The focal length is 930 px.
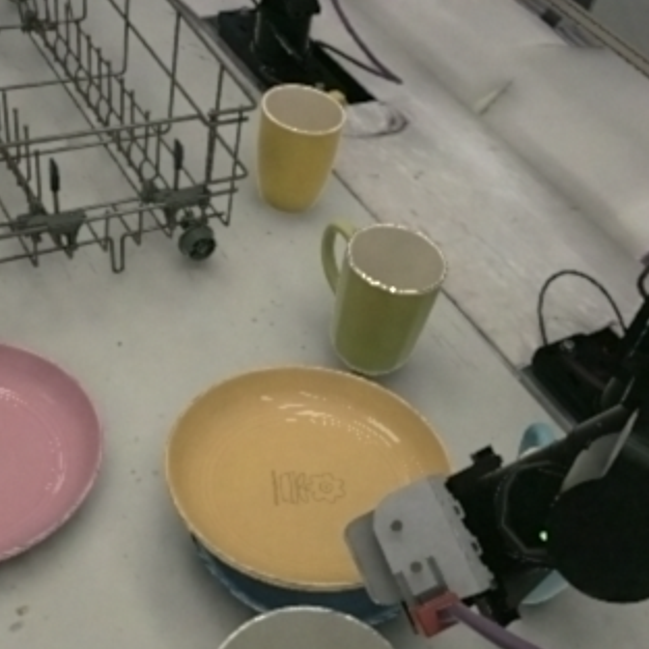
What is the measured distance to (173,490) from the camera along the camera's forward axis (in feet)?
1.94

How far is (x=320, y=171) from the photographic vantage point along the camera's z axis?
35.50 inches

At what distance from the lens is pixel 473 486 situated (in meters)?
0.49

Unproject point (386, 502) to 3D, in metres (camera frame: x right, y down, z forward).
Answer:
(0.028, 0.081, 0.415)

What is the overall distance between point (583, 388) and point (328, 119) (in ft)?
1.19

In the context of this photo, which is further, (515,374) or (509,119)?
(509,119)

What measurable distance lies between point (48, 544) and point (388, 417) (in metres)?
0.26

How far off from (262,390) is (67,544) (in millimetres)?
174

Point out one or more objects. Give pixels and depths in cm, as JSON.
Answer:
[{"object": "green mug", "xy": [380, 276], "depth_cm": 81.0}, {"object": "yellow mug", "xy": [297, 160], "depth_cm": 88.4}]

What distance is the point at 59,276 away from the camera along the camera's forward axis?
0.82 metres

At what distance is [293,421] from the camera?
68.9 centimetres

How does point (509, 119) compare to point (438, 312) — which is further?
point (509, 119)

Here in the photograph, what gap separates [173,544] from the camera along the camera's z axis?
0.65 metres

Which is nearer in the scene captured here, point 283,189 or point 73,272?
point 73,272

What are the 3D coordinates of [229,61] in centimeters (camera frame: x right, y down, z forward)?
(-11.2, -31.0, 112.9)

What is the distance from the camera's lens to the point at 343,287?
0.75 meters

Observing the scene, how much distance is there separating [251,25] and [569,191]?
16.94 inches

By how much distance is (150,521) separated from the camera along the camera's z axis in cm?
65.8
